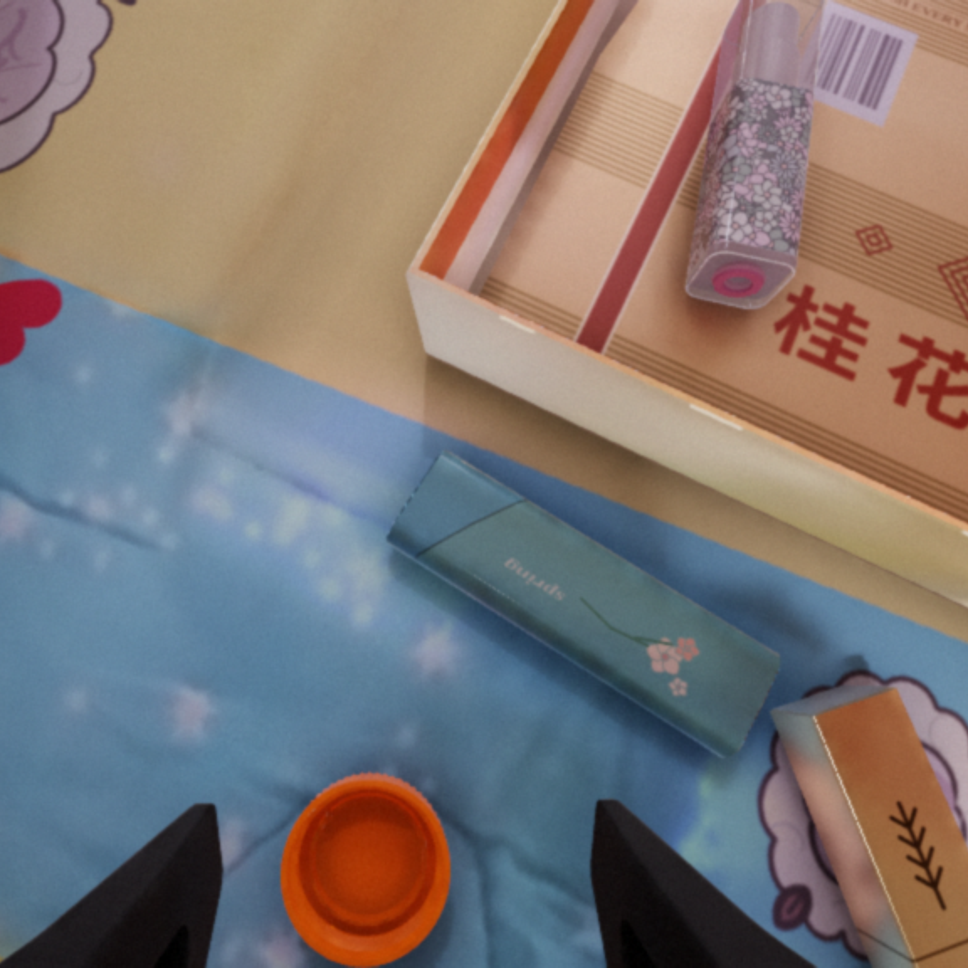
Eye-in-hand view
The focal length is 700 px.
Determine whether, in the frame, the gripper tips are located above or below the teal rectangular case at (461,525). below
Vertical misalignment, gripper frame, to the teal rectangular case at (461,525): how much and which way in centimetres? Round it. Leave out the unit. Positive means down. -3
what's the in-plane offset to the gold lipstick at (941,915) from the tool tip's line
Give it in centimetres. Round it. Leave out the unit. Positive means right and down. [9, 3]
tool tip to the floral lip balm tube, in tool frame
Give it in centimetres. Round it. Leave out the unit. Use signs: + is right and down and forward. [8, -10, 9]
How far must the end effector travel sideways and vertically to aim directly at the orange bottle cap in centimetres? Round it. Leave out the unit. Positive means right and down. [-1, 4]
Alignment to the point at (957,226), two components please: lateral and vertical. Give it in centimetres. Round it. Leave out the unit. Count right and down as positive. [14, -9]
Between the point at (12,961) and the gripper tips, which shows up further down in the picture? the point at (12,961)
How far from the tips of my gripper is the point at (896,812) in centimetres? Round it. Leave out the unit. 9
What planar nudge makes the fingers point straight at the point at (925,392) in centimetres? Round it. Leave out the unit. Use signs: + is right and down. [12, -5]
